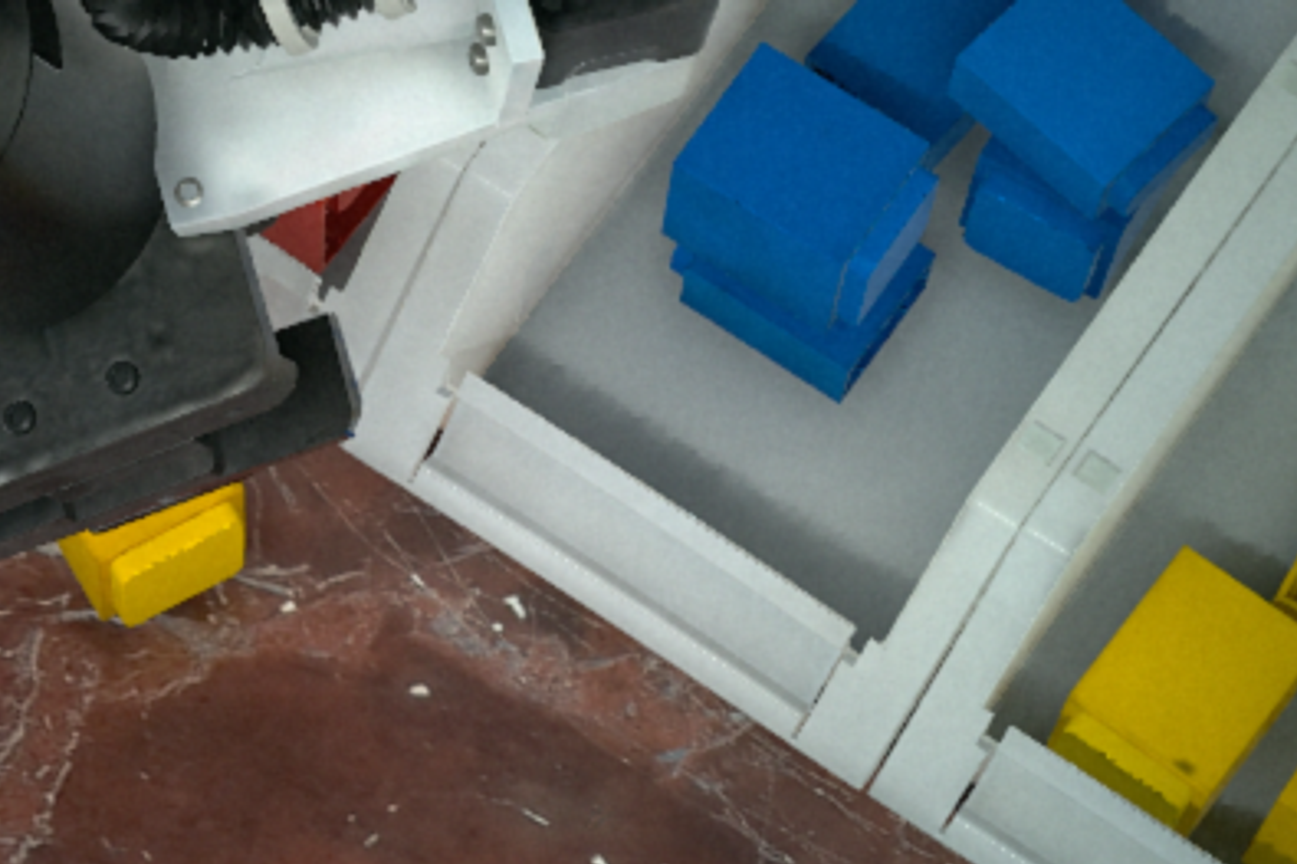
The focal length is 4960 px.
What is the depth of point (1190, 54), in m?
0.99
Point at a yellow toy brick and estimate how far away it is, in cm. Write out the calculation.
Pixel: (1232, 681)
Endpoints: (1113, 640), (1253, 746)
Apparent span = √((1253 - 1113)² + (746 - 640)²) = 176 px
Actual span ≈ 3.2 cm
Depth = focal length · actual span / apparent span = 4960 · 3.2 / 176 = 90.2 cm
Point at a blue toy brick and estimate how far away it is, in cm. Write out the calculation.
Pixel: (1137, 113)
Endpoints: (1000, 16), (1174, 170)
Apparent span = √((1174 - 1000)² + (170 - 16)²) = 232 px
Actual span ≈ 4.5 cm
Depth = focal length · actual span / apparent span = 4960 · 4.5 / 232 = 96.2 cm
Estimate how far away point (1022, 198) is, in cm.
96.4
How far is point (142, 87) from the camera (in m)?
0.76
